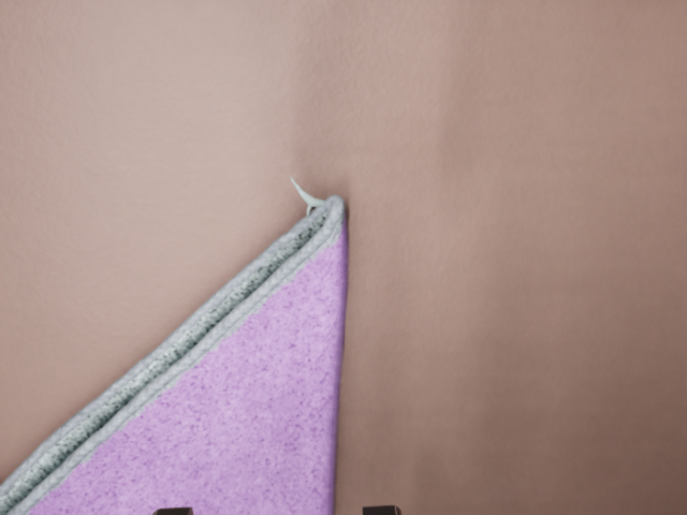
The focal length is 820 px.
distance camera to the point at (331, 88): 24 centimeters
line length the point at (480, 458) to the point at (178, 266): 11 centimeters
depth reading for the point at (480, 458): 25 centimeters
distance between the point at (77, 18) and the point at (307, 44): 7 centimeters
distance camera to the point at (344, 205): 23 centimeters
